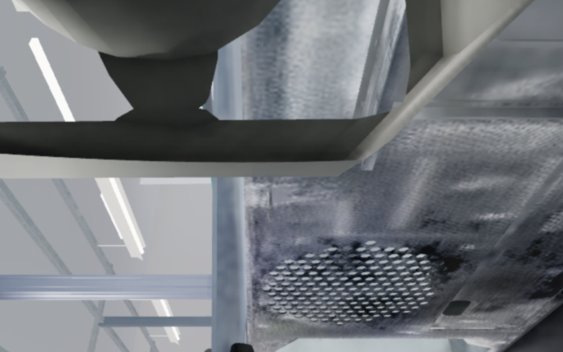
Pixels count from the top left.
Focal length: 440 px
Determine whether point <357, 233> is located at a distance greater than 30 cm from the camera. (yes/no) no
What's the range from the camera to point <505, 300>? 23 cm
Tell me the distance from the viewpoint to point <477, 269>. 20 cm
